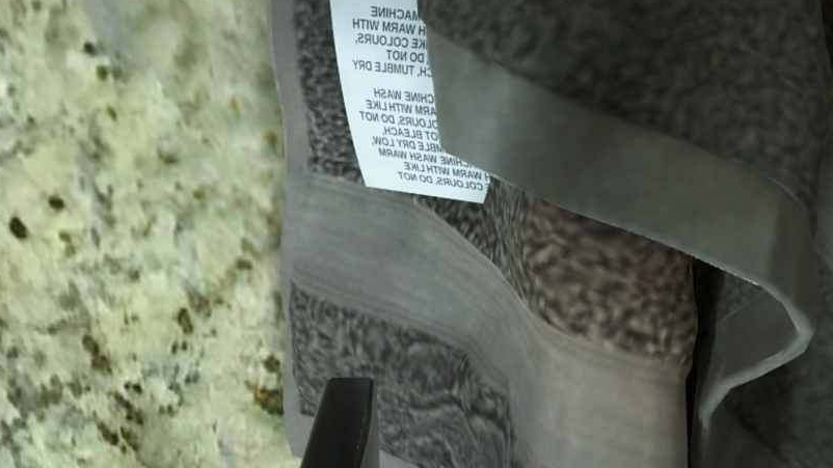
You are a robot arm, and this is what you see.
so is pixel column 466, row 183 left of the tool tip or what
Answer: Yes
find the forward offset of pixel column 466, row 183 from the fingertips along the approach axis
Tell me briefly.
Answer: Still 8.3 cm.
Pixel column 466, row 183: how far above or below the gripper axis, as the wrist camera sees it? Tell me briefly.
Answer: Should be 1.2 cm up.
